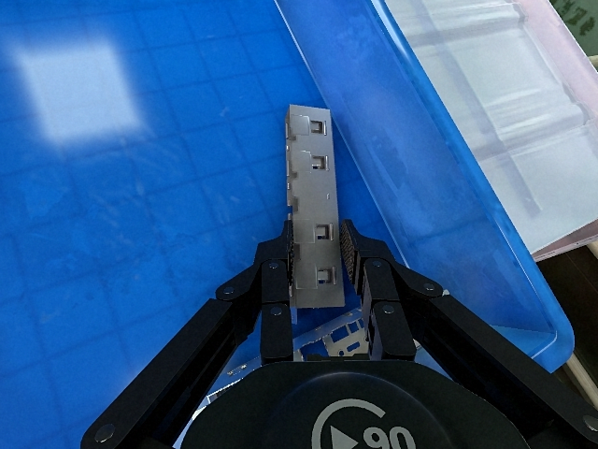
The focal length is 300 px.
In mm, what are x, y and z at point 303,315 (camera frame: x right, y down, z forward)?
(2, 52, 171)

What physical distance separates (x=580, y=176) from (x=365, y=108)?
0.234 metres

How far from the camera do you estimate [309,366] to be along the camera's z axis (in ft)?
0.259

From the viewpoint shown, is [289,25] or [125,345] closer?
[125,345]

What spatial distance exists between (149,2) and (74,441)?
0.261 meters

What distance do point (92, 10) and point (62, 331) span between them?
0.199m

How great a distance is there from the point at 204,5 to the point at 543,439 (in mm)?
284

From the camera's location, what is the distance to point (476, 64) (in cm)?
28.0

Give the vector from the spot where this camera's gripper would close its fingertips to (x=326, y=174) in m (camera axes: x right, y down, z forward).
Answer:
(0.006, -0.034, 0.005)

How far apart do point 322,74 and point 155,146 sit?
12.2 centimetres

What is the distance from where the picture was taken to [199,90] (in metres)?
0.196

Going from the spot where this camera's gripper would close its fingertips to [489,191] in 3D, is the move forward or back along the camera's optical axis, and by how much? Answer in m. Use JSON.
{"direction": "back", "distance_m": 0.039}

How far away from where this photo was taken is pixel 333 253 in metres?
0.166

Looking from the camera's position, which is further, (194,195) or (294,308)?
(194,195)

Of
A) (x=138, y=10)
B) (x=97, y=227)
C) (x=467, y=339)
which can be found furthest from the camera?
(x=138, y=10)

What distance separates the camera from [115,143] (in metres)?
0.174

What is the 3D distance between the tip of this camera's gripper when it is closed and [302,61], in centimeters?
13.4

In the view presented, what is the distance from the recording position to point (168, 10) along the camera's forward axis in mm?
208

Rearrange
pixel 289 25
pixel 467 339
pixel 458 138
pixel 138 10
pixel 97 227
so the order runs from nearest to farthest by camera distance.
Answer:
pixel 467 339, pixel 458 138, pixel 97 227, pixel 138 10, pixel 289 25

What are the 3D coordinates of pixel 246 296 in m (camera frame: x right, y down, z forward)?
(-0.019, 0.026, 0.110)

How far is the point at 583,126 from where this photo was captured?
28.9 centimetres

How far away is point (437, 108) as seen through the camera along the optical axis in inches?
5.56

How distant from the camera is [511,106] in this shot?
0.275 meters

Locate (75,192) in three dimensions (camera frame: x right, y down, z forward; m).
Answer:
(-0.122, -0.018, 0.162)

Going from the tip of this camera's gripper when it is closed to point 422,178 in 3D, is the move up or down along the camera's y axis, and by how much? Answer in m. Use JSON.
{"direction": "up", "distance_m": 0.028}

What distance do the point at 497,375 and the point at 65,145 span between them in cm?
22.5

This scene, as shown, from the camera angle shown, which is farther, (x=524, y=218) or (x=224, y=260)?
(x=524, y=218)
